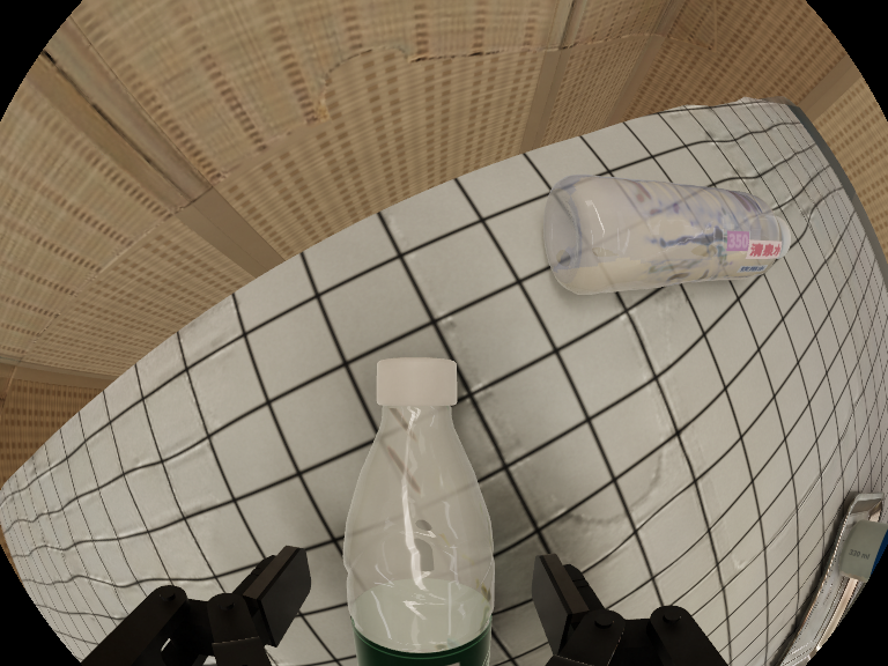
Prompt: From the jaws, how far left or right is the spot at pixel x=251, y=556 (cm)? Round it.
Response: For the spot at pixel x=251, y=556: 10 cm to the left.

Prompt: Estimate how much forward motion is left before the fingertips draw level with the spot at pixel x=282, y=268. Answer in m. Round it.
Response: 0.06 m in the pointing direction.

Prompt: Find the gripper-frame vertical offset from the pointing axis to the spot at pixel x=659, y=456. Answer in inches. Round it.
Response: The TCP, moving up or down in the gripper's frame to center on the spot at pixel x=659, y=456, needs to go 1 in up.

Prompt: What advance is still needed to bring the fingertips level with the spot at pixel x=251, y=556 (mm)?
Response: 36 mm ahead.

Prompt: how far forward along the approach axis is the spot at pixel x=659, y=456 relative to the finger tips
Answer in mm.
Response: Roughly 43 mm.

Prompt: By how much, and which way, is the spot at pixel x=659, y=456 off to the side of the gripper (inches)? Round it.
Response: Something like 5 in to the right.

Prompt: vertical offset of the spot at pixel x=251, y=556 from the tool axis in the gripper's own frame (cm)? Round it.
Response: The up/down move of the end effector in its own frame that lines it up with the spot at pixel x=251, y=556 is 3 cm down.

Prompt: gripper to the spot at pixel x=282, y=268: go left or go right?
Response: I'm going with left.

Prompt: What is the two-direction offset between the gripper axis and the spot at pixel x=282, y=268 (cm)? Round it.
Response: The alignment correction needed for the spot at pixel x=282, y=268 in the tool frame is 8 cm to the left and 13 cm up.

